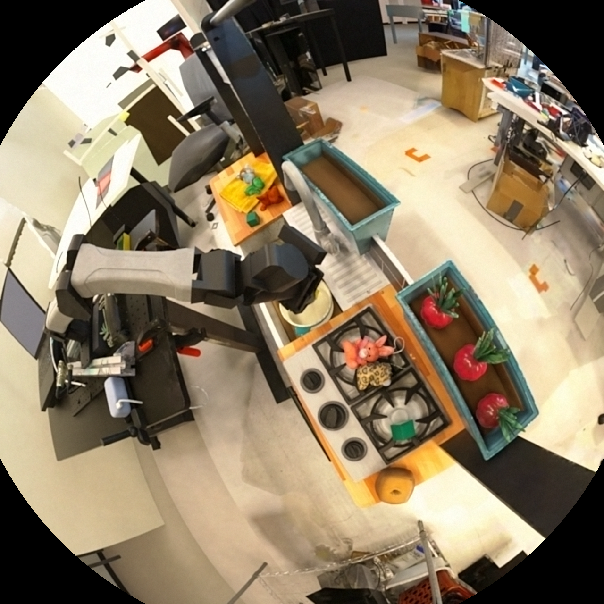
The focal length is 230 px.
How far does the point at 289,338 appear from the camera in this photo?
58.1 centimetres

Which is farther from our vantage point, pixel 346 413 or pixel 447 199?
pixel 447 199

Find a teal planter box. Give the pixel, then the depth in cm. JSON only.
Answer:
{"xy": [348, 199], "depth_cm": 40.6}

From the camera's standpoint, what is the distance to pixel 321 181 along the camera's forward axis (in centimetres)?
43.9

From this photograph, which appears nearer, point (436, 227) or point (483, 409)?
point (483, 409)

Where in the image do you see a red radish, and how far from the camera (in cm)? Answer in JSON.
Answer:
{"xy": [474, 359], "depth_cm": 23.0}

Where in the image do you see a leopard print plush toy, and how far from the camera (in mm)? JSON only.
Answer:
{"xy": [364, 374], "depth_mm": 371}

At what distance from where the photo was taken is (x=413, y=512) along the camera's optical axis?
0.667 metres

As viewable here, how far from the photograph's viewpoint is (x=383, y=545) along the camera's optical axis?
2.073 feet

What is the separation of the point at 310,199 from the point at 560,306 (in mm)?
1400

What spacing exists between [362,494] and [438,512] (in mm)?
811

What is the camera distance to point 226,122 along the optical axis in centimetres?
90.6

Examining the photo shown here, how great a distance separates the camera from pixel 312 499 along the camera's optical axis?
825 millimetres

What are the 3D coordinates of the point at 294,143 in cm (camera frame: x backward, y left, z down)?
(-43.8, 1.6, -35.1)

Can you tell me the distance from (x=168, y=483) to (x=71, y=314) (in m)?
1.506

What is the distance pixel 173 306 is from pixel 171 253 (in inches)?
15.02

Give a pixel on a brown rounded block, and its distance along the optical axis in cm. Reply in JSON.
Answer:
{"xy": [391, 489], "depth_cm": 29.6}

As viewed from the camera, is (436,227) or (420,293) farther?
(436,227)

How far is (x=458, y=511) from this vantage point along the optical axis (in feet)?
1.932

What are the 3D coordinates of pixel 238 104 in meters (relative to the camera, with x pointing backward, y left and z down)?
(-0.535, 0.200, -0.624)

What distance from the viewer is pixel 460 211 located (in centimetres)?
102.8
